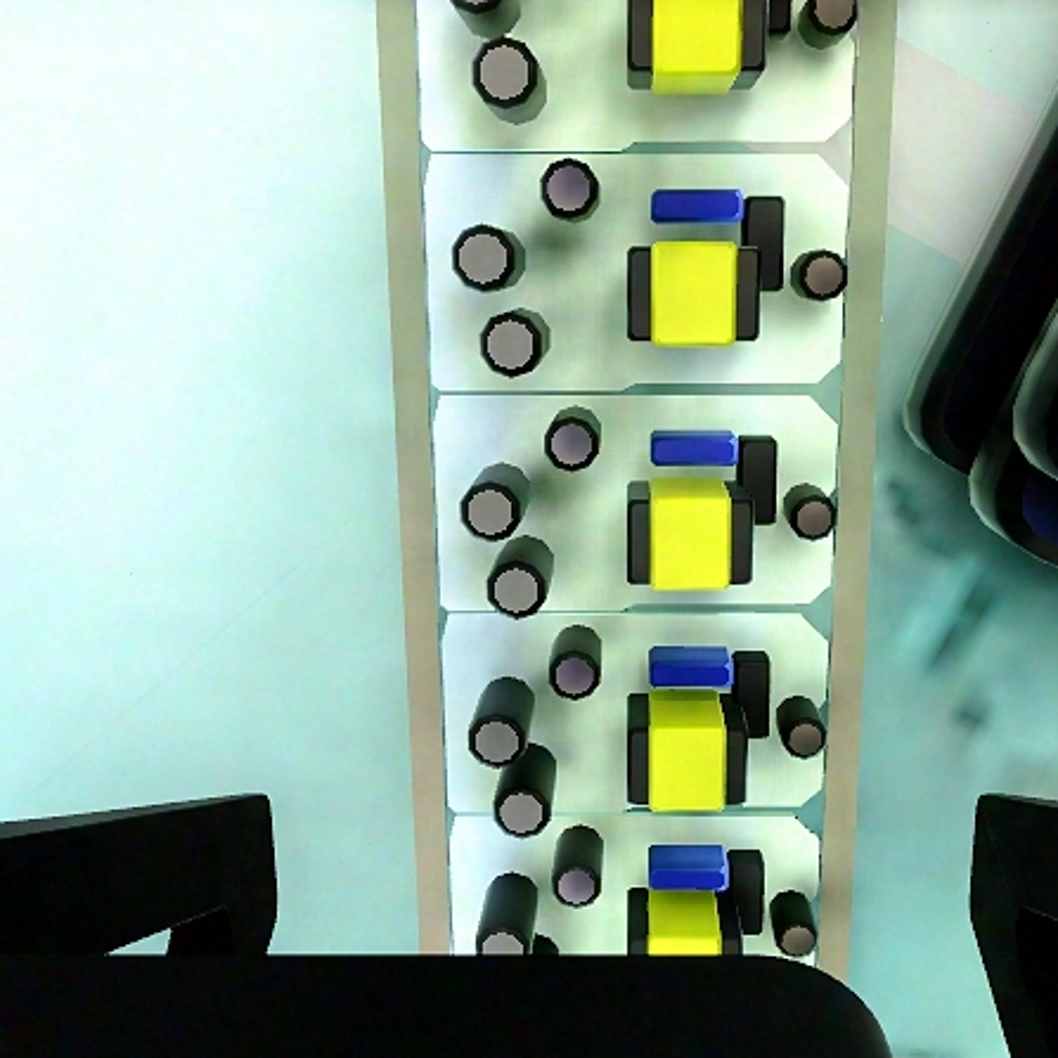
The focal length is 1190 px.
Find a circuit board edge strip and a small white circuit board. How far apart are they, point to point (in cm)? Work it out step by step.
Circuit board edge strip: at (396, 84), depth ~ 14.9 cm
Small white circuit board: at (510, 727), depth ~ 15.4 cm
Offset in the image plane ~ 8.2 cm
Depth offset = 15.4 - 14.9 = 0.5 cm
Distance = sqrt(offset in the image plane**2 + depth offset**2) = sqrt(8.2**2 + 0.5**2) = 8.2 cm
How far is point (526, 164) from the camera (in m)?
0.151
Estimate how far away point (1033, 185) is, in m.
0.141
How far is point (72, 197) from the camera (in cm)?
15.4
